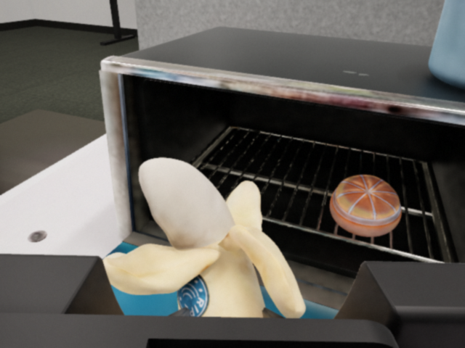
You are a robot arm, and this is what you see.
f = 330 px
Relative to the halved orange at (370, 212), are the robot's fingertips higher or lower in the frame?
The robot's fingertips are lower in the frame.
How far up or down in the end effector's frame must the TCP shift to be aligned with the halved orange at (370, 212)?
The gripper should go 0.8in down.
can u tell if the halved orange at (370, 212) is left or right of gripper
Right, no doubt.
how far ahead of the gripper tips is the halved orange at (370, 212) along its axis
The halved orange at (370, 212) is 4.5in ahead.
